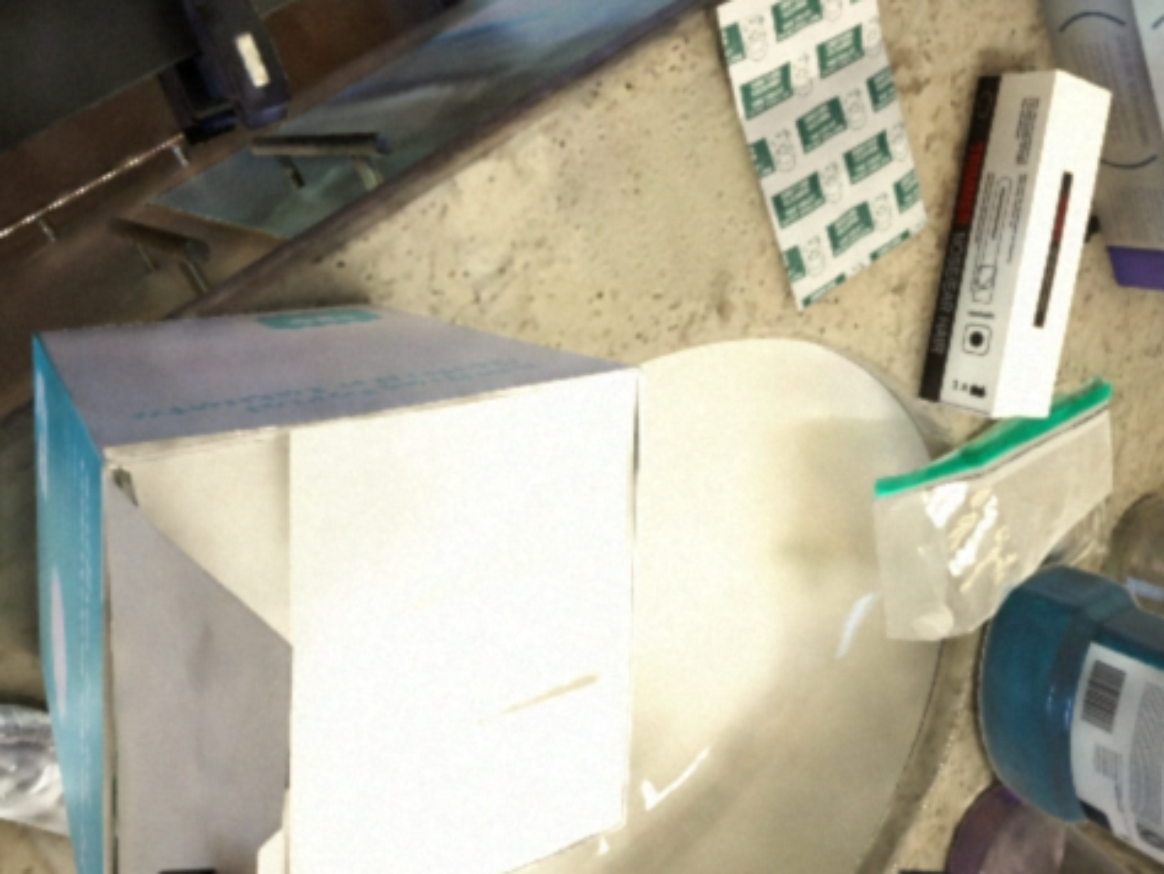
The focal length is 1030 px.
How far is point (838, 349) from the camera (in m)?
0.468
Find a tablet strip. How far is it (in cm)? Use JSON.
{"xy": [841, 77], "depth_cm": 43.8}
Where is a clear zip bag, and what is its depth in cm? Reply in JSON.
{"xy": [954, 565], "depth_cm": 52.5}
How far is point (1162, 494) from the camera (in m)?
0.624
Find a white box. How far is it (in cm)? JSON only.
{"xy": [430, 654], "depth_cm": 19.4}
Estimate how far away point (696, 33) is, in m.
0.400
